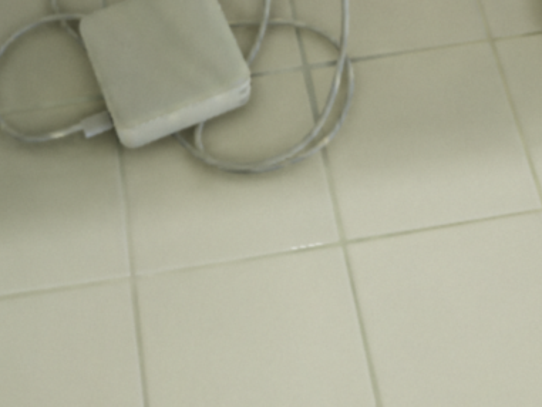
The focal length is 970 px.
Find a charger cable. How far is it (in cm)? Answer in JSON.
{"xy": [251, 167], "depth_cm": 50.9}
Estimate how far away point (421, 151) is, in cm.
53.6
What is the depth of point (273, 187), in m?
0.526
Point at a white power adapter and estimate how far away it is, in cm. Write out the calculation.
Location: (157, 76)
Edge pixels: (99, 85), (233, 35)
Apparent size = √((233 − 99)² + (85 − 35)²) = 143 px
Physical size ≈ 7.7 cm
Distance from the camera = focal length × physical size / apparent size = 970 × 7.7 / 143 = 52.2 cm
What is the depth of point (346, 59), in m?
0.560
